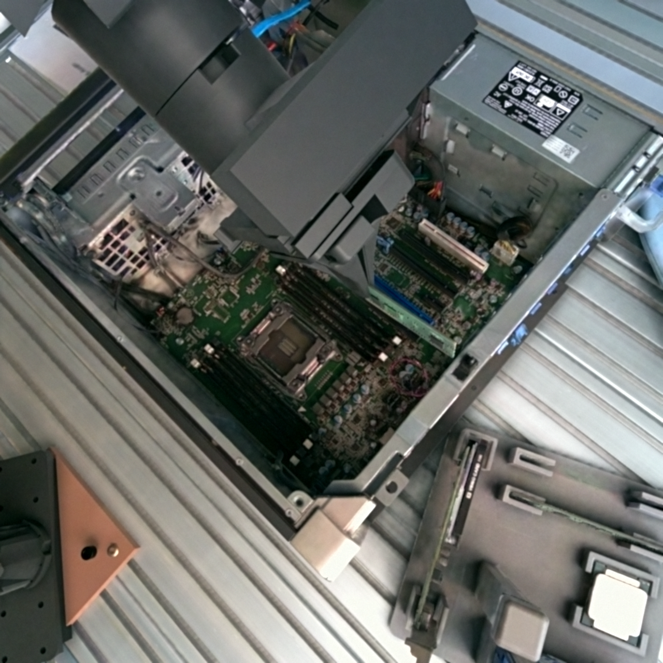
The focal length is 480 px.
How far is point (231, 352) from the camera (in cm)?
51.2
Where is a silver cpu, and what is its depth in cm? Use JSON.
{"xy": [608, 599], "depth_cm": 41.2}
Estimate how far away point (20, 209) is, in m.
0.455
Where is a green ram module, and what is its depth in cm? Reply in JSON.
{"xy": [432, 334], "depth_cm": 28.9}
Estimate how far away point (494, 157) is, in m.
0.416
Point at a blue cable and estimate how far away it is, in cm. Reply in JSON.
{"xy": [276, 18], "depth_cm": 46.0}
